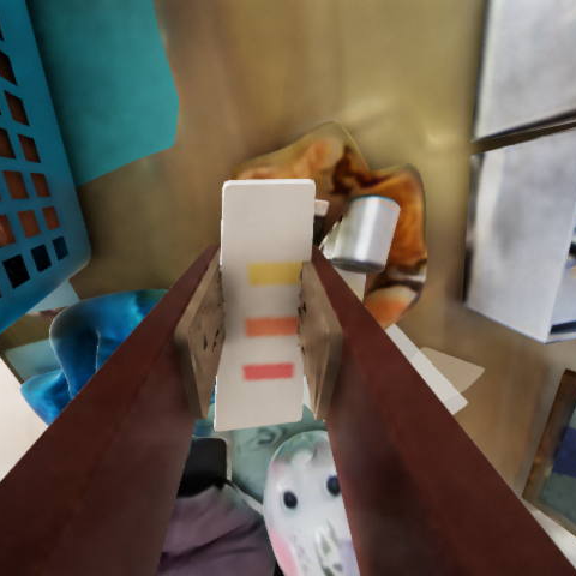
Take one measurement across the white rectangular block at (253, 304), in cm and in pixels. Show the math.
Real size ≈ 2.1 cm
Endpoints: (223, 303), (299, 306)
Size in pixels = √((299 − 223)² + (306 − 303)²) = 76 px
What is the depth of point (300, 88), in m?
0.145
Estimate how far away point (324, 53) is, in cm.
14.0
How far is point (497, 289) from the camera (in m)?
0.169
